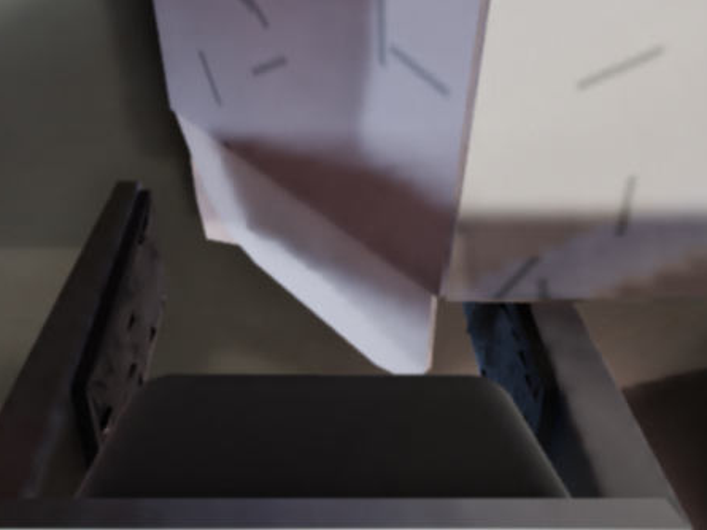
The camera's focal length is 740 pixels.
How much distance separates the camera from pixel (80, 286), in inches? Number only.

4.0

How far would I have to move to get from pixel (356, 302) to pixel (364, 83) in a straight line, in inches? Number only.

1.7

What's the range from the camera to pixel (364, 83), in inches? Number only.

3.5

Pixel (3, 251) or pixel (493, 345): which one is nearer the camera?

pixel (493, 345)

How far is it from pixel (80, 286) over to pixel (493, 345), in inches? Number only.

2.4

Estimate the camera's range to pixel (602, 305). Report lengths in inches. Number only.

6.9

Estimate the distance between the camera and pixel (356, 302). Report lengths in inches. Number only.

4.7

Pixel (3, 251) from pixel (602, 305), distance, in inches? Number only.

5.2

